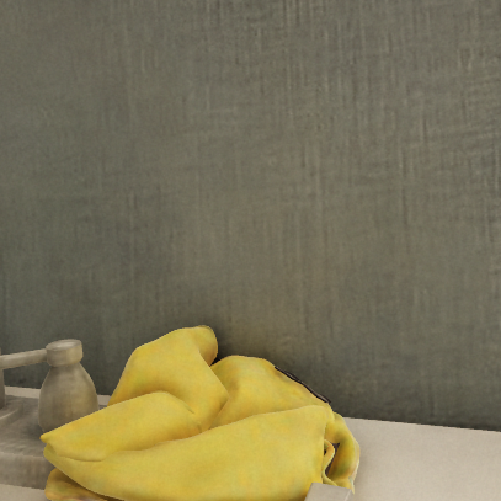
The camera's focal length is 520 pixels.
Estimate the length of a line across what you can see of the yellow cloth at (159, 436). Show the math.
Actual size: about 12.3 cm
Opposite edges: (45, 456), (330, 408)
Apparent size = sqrt((330 - 45)^2 + (456 - 408)^2) = 289 px
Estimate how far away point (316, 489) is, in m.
0.203
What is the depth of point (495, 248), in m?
0.278
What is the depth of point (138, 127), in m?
0.309
